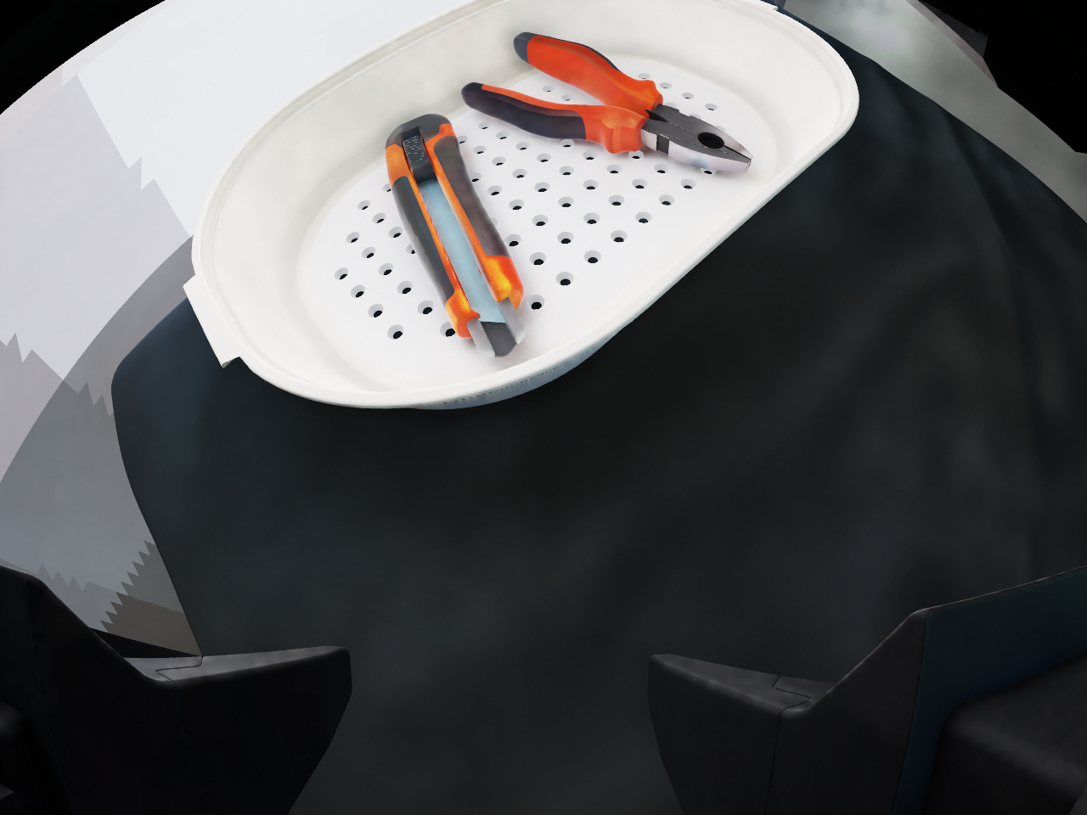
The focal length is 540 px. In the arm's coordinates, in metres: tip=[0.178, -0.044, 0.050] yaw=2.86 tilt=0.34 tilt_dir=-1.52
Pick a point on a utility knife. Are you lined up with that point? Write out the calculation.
Utility knife: pixel (475, 311)
Where the gripper would land: (538, 670)
Offset right in the picture ≈ -0.020 m
Offset up in the picture ≈ 0.121 m
Picture right, in the arm's axes = (cos(yaw), sin(yaw)) = (cos(2.86), sin(2.86)) = (-0.961, 0.278)
Picture up, in the arm's axes = (-sin(yaw), cos(yaw)) = (-0.278, -0.961)
Move = offset right × picture right + offset up × picture up = -0.020 × (-0.961, 0.278) + 0.121 × (-0.278, -0.961) = (-0.014, -0.122) m
New position = tip + move = (0.178, -0.044) + (-0.014, -0.122) = (0.164, -0.166) m
Distance to move = √((-0.014)² + (-0.122)²) = 0.123 m
Lined up (within 0.02 m)? 0.123 ≥ 0.02, so no
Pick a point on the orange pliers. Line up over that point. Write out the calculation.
Orange pliers: pixel (583, 66)
Where the gripper would land: (538, 670)
Offset right in the picture ≈ 0.027 m
Offset up in the picture ≈ 0.275 m
Picture right, in the arm's axes = (cos(yaw), sin(yaw)) = (cos(2.86), sin(2.86)) = (-0.961, 0.278)
Picture up, in the arm's axes = (-sin(yaw), cos(yaw)) = (-0.278, -0.961)
Move = offset right × picture right + offset up × picture up = 0.027 × (-0.961, 0.278) + 0.275 × (-0.278, -0.961) = (-0.102, -0.257) m
New position = tip + move = (0.178, -0.044) + (-0.102, -0.257) = (0.076, -0.301) m
Distance to move = √((-0.102)² + (-0.257)²) = 0.277 m
Lined up already (within 0.02 m)? 0.277 ≥ 0.02, so no
